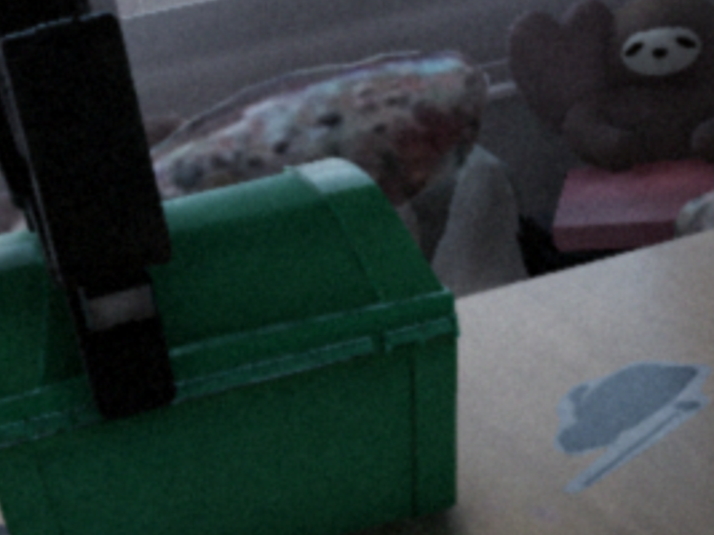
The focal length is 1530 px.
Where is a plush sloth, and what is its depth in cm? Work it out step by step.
Pixel: (653, 105)
Endpoints: (633, 3), (649, 163)
Span in pixels = √((649 − 633)² + (163 − 3)²) = 161 px
Real span ≈ 19.6 cm
Distance = focal length × real span / span in pixels = 1530 × 19.6 / 161 = 186.3 cm
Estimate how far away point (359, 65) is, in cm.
163.6
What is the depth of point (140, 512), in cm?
42.9
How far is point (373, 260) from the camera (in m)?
0.415
